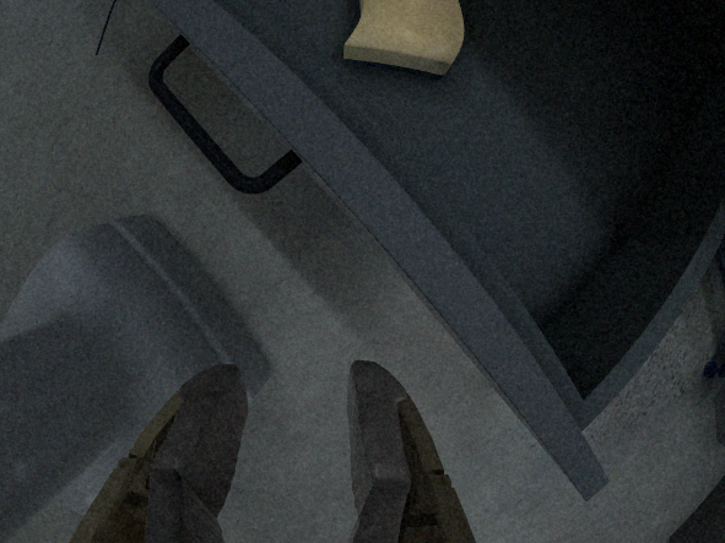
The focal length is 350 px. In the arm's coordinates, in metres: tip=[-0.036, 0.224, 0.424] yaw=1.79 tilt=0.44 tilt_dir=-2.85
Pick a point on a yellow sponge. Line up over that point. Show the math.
Yellow sponge: pixel (427, 38)
Going straight down, the gripper lands at: (334, 249)
Gap right in the image: about 0.070 m
Gap up in the image: about 0.170 m
Image right, in the arm's axes = (cos(yaw), sin(yaw)) = (cos(1.79), sin(1.79)) = (-0.217, 0.976)
Image up, in the arm's axes = (-sin(yaw), cos(yaw)) = (-0.976, -0.217)
Move = gap right * image right + gap up * image up = 0.070 * (-0.217, 0.976) + 0.170 * (-0.976, -0.217) = (-0.181, 0.031) m
Target = tip + move = (-0.036, 0.224) + (-0.181, 0.031) = (-0.217, 0.255) m
Distance to move = sqrt((-0.181)^2 + 0.031^2) = 0.184 m
Lined up already (within 0.02 m)? 0.184 >= 0.02, so no
